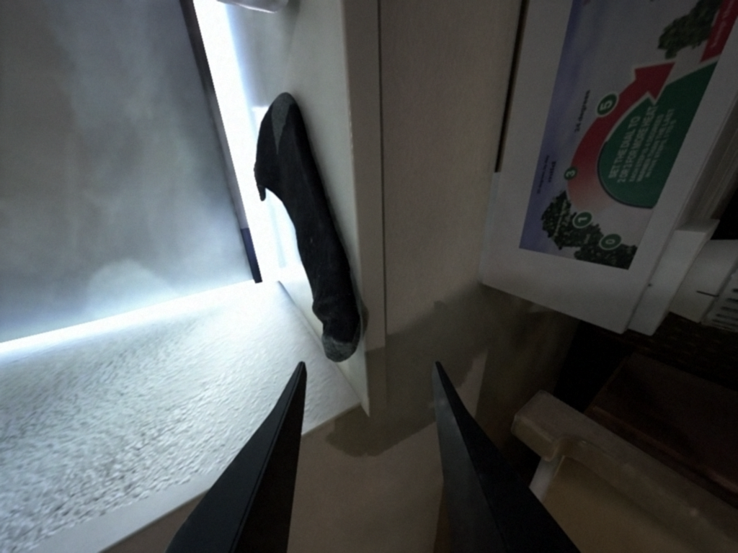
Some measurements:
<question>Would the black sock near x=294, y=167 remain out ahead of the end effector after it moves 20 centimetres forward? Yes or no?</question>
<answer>No.</answer>
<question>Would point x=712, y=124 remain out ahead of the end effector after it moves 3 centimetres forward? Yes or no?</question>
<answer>Yes.</answer>
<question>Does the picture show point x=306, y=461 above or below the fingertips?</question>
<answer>Below.</answer>
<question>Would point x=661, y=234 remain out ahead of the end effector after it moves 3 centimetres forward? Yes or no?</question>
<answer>Yes.</answer>
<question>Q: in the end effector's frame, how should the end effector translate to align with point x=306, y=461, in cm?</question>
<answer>6 left, then 15 down</answer>
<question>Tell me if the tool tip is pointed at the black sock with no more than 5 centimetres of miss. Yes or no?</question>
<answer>No.</answer>
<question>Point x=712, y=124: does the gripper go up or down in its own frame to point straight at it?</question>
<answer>up</answer>
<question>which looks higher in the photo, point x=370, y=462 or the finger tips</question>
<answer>The finger tips.</answer>
